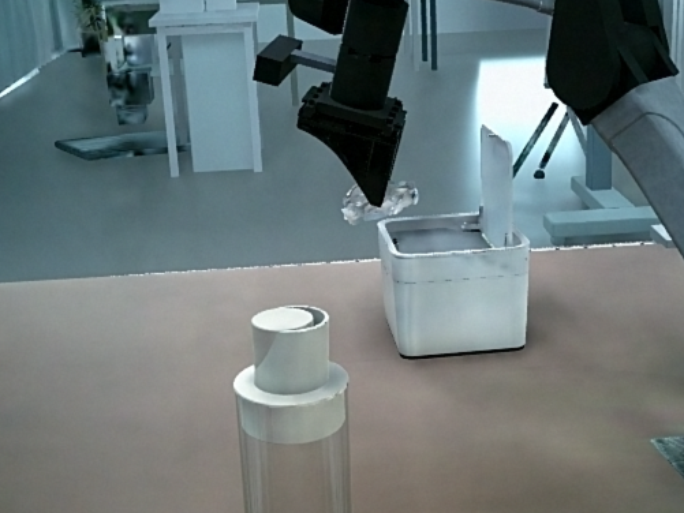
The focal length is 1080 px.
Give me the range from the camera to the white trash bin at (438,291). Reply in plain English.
The estimated depth of the white trash bin at (438,291) from the camera is 1.119 meters.

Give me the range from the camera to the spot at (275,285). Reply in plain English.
The estimated depth of the spot at (275,285) from the camera is 1.402 meters.

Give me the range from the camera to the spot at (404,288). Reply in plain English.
The estimated depth of the spot at (404,288) from the camera is 1.118 meters.

